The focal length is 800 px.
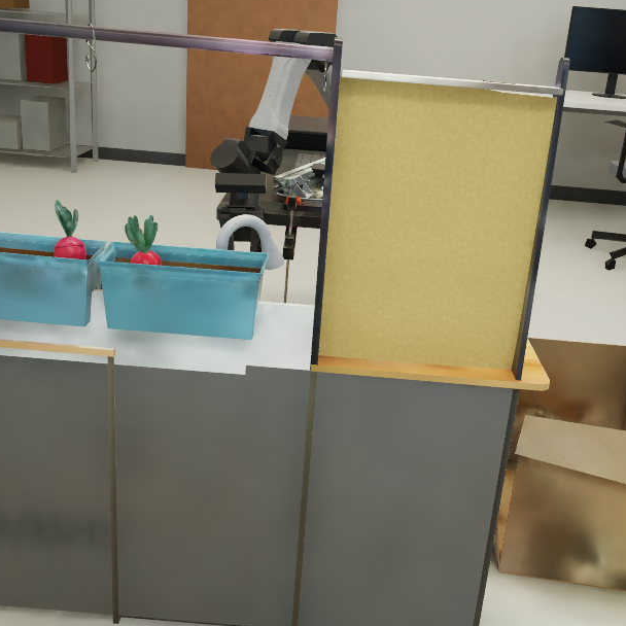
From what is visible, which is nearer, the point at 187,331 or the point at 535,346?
the point at 187,331

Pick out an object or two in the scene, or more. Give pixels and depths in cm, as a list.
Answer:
- gray faucet spout (231,224): 132.4 cm
- blue planter (219,283): 123.9 cm
- red radish (74,246): 126.9 cm

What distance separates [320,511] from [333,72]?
75.1 centimetres

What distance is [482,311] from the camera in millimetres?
1313

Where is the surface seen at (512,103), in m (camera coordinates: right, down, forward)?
(0.298, -0.314, 1.191)

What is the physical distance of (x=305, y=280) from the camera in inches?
135.38

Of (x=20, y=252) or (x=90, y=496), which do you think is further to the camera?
(x=90, y=496)

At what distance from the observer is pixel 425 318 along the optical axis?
1.32m

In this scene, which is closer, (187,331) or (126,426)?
(187,331)

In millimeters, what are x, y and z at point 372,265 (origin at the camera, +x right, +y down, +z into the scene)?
(96, -77, 1291)

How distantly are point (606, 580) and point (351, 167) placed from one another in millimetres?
1094

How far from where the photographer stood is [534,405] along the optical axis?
82.29 inches

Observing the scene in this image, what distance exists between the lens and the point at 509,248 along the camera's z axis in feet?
4.17

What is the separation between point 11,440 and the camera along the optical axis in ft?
4.61

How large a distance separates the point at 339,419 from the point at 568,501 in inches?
25.50

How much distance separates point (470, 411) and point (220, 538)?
50.6cm

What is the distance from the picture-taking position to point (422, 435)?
1.37 metres

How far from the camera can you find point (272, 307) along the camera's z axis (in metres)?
1.29
